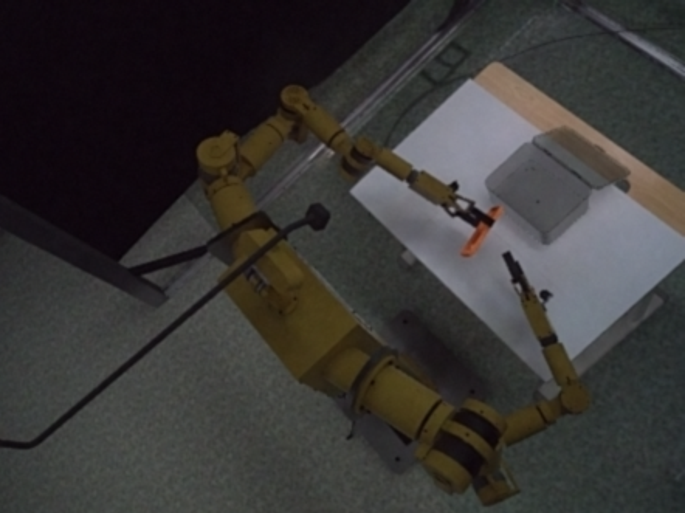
<question>width of the transparent grey box near (546, 206) in m?</question>
<answer>approximately 0.32 m</answer>
<question>Let me know the depth of the transparent grey box near (546, 206). Use m.</question>
<answer>approximately 1.79 m</answer>
